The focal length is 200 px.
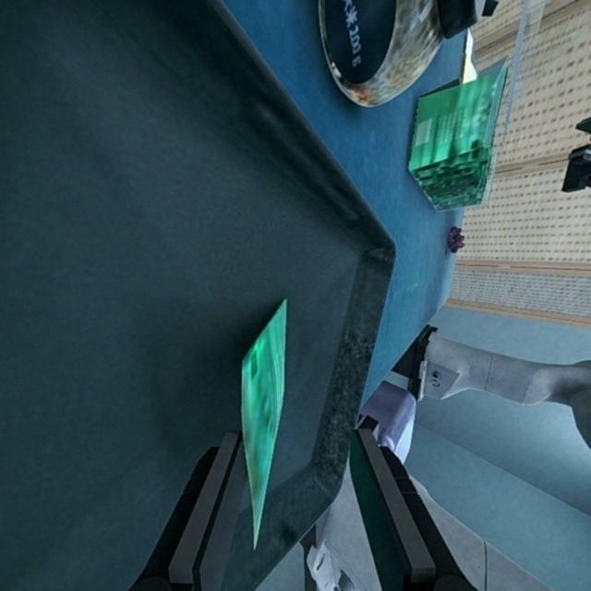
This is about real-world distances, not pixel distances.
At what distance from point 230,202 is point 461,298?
1928mm

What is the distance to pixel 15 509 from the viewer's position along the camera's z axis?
0.070 metres

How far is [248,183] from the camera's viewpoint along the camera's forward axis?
0.113 metres

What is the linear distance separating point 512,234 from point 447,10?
1409mm

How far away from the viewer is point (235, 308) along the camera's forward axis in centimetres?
11.9

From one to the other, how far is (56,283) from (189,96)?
0.090 metres

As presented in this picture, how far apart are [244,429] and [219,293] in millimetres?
68

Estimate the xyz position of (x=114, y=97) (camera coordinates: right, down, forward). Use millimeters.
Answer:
(-66, -72, 71)

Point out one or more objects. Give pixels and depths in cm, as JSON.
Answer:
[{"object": "clear box", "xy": [473, 190], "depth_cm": 31.3}, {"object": "green tea sachet", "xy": [448, 113], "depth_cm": 24.9}]

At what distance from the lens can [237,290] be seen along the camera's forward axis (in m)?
0.119

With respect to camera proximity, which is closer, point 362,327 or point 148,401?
point 148,401

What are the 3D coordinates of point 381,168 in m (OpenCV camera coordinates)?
(0.102, -0.150, 0.231)

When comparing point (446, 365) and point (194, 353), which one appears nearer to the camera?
point (194, 353)

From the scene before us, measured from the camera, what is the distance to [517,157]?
89.9 cm

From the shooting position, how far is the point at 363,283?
0.222 m

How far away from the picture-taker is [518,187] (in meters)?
0.948

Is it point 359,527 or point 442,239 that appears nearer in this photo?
point 359,527

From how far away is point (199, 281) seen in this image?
4.02 inches
